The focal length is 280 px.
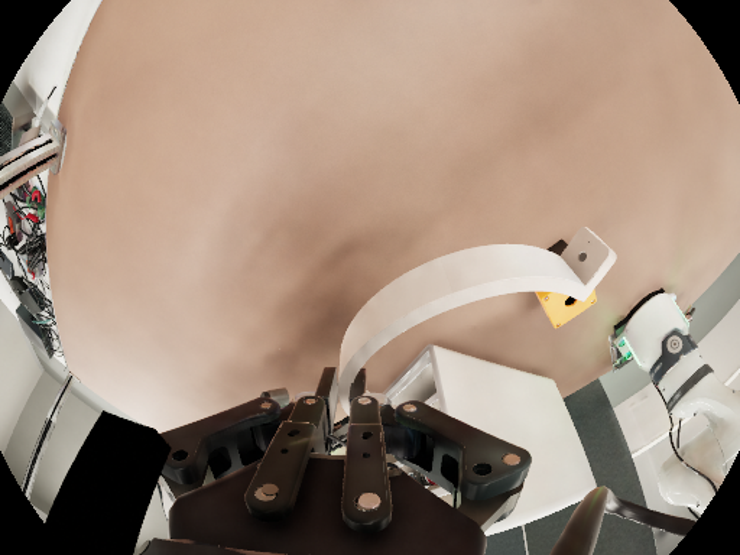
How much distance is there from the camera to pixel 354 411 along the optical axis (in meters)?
0.100

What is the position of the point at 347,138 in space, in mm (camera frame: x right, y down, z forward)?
(-21, -133, 245)

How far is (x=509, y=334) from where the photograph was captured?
0.418m

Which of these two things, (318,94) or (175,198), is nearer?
(318,94)

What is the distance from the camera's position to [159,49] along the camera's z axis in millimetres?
164

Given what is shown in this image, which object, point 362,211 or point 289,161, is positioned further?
point 362,211

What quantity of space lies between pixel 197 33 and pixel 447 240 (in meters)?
0.358

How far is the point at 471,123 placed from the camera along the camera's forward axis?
0.761 ft

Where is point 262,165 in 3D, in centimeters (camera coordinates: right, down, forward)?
(-11.1, -11.5, 25.9)

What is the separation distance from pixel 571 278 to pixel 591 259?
15 millimetres

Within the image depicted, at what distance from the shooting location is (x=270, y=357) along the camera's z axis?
455 mm

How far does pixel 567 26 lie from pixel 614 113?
0.117 metres

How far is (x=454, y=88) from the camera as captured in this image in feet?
0.696

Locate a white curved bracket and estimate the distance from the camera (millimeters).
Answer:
(522, 269), 97 millimeters

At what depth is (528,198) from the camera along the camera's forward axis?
0.909 feet

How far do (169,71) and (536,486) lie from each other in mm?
668

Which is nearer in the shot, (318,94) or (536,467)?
(318,94)

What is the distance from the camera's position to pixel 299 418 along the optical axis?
0.309ft
